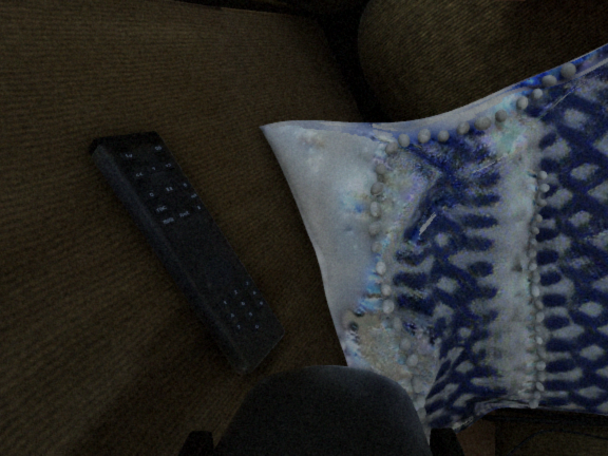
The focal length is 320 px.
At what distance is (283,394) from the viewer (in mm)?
101

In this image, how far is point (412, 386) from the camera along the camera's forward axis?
26.3cm

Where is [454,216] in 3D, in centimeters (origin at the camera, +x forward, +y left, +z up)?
(26.3, -13.2, 1.0)

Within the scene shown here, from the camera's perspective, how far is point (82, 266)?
19.0 cm

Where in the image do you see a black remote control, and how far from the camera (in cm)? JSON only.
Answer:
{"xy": [231, 315], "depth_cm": 22.0}

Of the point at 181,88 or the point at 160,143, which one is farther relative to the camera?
the point at 181,88

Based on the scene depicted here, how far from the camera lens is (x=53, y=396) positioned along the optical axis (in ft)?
0.53

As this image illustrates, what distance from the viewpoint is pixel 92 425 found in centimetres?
16.8

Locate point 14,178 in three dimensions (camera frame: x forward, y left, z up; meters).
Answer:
(0.185, 0.153, 0.026)

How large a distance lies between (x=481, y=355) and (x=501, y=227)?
0.404ft

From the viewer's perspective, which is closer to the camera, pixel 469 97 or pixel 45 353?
pixel 45 353

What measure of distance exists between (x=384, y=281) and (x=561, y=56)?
1.015 ft

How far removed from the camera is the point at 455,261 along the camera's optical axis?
0.27 m

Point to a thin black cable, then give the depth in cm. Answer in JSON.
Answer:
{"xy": [531, 413], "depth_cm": 32.1}

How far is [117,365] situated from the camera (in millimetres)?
183

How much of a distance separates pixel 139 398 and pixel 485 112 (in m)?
0.33

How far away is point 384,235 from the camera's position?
10.54 inches

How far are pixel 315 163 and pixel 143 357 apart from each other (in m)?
0.20

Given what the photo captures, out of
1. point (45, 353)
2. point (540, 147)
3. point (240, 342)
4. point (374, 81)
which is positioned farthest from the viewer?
point (374, 81)
